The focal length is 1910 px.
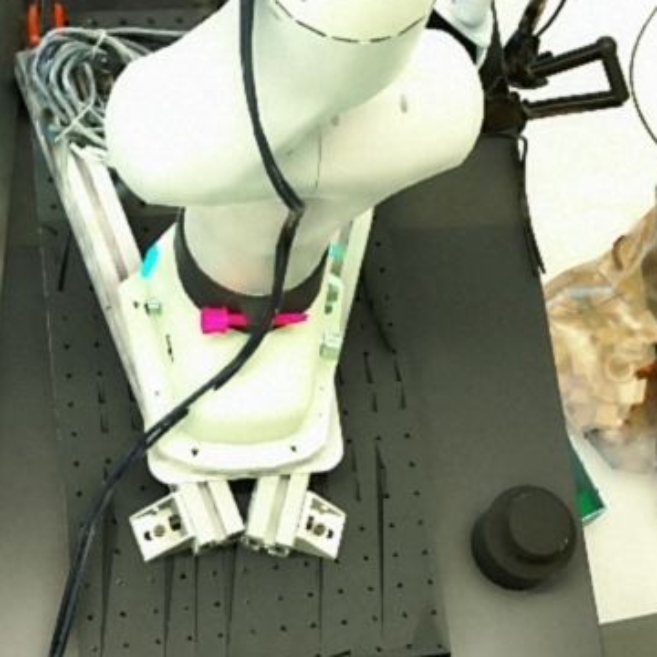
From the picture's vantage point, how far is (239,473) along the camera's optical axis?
5.081 feet

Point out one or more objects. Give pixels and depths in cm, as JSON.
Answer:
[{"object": "black stepped cylinder", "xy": [515, 548], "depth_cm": 155.8}]

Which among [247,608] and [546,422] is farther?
[546,422]

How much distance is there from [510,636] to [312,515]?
0.194 m

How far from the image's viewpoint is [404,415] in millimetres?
1638

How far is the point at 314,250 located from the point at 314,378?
15.3 cm

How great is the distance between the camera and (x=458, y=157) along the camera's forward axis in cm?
128.7

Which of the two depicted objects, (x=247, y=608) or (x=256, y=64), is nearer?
(x=256, y=64)

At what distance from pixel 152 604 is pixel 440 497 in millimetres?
263

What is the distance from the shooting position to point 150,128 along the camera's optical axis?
121.1 centimetres

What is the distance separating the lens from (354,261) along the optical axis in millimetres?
1634

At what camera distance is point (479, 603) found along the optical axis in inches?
63.18

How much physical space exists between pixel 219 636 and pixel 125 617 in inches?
3.11

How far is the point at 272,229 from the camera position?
4.451 feet

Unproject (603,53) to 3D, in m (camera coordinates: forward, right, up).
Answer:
(1.716, 0.249, 0.249)

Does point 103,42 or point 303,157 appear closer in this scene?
point 303,157

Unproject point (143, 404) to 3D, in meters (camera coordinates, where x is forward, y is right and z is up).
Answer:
(1.554, -0.150, -0.061)

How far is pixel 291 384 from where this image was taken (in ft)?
4.899
